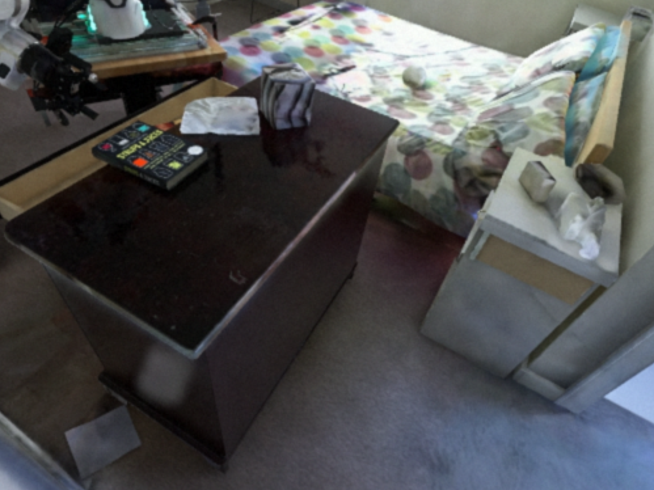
Looking through the camera, the crumpled tissue near (591, 229) is about 1.105 m away.
Looking through the camera, point (332, 266) is about 1.329 m away.
Looking through the camera, the dark book near (168, 159) is about 0.934 m away.
Looking through the camera, point (295, 75) is about 1.069 m away.
